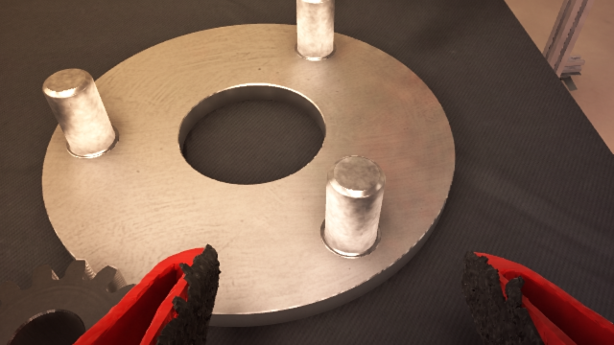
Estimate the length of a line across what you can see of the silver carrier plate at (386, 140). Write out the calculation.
True span ~ 13.1 cm
Edges: (55, 232), (446, 116)
Span in the image = sqrt((446 - 55)**2 + (232 - 116)**2) = 408 px
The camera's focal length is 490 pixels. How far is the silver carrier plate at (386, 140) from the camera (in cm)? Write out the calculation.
Distance = focal length * true span / span in the image = 490 * 13.1 / 408 = 15.7 cm
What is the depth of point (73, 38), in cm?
22.4
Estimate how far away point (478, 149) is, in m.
0.17
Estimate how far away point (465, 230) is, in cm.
15.1
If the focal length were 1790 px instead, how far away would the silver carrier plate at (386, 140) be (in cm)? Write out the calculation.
Distance = focal length * true span / span in the image = 1790 * 13.1 / 408 = 57.5 cm
